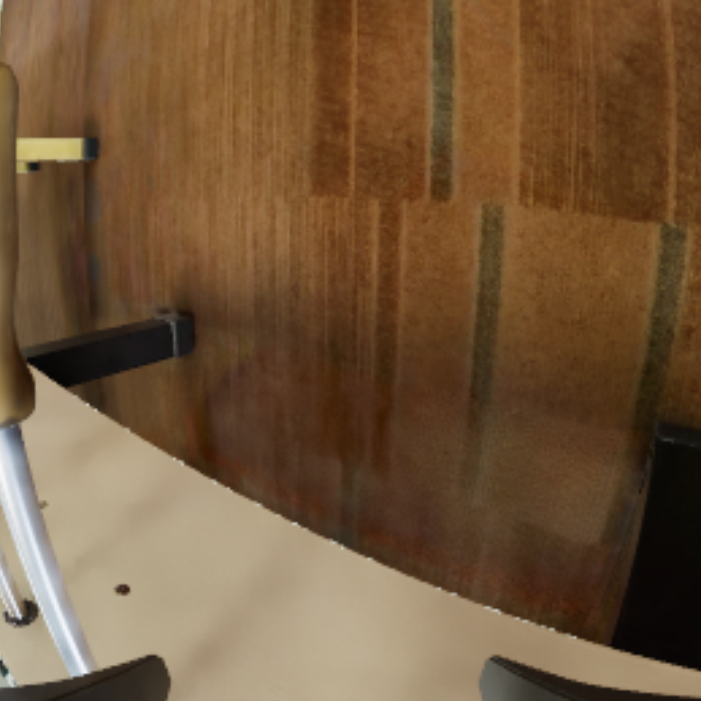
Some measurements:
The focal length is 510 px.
What distance separates the point at [250, 242] from the point at [163, 258]? Give it in centimeters. Just the number. 39
What distance separates the point at [515, 585] from the camera? Give it in centimeters. Just the number. 98
What distance separates the point at [677, 312] from the camera? Give it in centimeters. Just the number. 69
Please report the distance between the lens and the point at [163, 258]. Give it in centimeters. Just the number. 141
Judging from the image, how far is the point at [477, 339] from the point at [345, 472]? Give it in centimeters. Just the number. 48
How far is the point at [477, 339] from where the picture was taken? Give it in centimeters. Just the number. 91
Compute the depth of the point at [345, 472] in camera coordinates. Give it in centimeters. Just the number. 118
